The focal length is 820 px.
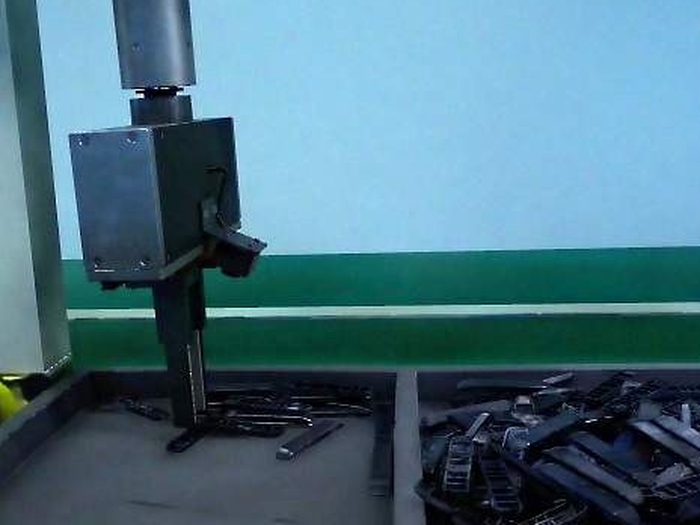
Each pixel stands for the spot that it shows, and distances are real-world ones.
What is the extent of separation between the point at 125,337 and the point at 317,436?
346mm

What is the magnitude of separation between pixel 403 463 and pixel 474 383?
115 millimetres

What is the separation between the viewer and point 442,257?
3.562 ft

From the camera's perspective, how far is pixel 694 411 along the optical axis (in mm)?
481

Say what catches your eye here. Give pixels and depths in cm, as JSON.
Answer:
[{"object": "grey post", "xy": [2, 83], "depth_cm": 49.9}]

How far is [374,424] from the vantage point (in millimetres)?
512

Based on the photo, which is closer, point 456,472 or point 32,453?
point 456,472

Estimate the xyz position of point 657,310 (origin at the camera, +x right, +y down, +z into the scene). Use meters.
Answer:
(0.293, 0.045, 0.794)

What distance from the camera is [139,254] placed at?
0.412 m

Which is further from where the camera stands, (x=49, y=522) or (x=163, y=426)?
(x=163, y=426)

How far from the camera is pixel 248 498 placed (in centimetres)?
43.2

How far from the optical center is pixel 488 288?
2.979ft

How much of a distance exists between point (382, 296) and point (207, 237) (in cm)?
42.5

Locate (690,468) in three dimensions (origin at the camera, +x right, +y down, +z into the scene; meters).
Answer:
(0.159, 0.096, 0.389)

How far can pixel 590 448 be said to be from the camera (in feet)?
1.327

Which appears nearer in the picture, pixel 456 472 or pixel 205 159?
pixel 456 472

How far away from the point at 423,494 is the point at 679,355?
1.224ft

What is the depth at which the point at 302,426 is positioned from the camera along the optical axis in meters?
0.518
